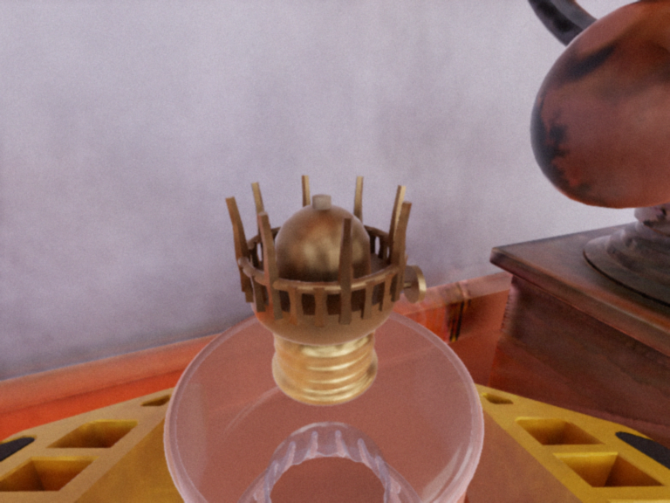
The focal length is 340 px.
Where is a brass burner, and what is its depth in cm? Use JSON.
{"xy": [298, 275], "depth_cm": 5.8}
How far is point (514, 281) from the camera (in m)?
0.121
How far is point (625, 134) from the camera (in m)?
0.039
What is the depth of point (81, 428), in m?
0.067
